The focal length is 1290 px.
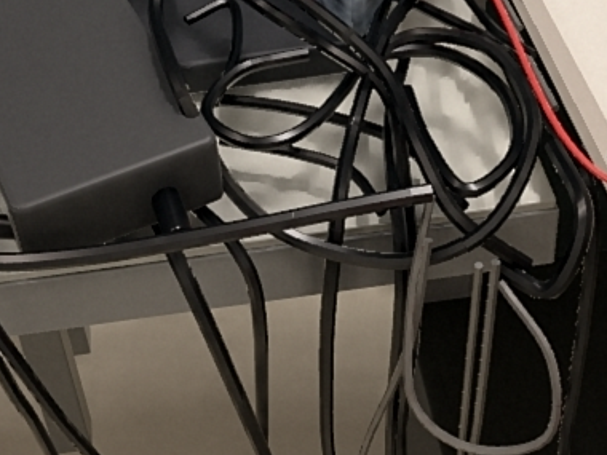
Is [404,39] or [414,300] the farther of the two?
[404,39]

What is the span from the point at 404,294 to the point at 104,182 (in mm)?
106

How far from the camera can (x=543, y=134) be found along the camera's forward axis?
1186 mm

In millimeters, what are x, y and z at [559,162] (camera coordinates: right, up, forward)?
(81, 21, 409)

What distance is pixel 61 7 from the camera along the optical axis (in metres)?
0.463

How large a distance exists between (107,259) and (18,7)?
0.423 ft

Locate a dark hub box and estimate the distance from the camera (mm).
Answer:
(107, 94), 425 mm

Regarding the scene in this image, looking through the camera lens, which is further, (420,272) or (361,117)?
(361,117)

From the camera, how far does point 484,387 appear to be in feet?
1.433

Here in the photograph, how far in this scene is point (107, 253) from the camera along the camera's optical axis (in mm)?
384

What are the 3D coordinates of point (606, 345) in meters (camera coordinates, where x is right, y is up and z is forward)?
(0.231, -0.090, 0.997)

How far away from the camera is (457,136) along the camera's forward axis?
46.4 centimetres

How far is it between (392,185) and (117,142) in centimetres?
9.0

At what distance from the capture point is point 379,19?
480mm

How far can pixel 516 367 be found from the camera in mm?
986

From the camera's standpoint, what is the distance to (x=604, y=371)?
3.214 ft

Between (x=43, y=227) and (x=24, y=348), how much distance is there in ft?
2.366

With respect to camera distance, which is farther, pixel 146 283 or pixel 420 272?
pixel 146 283
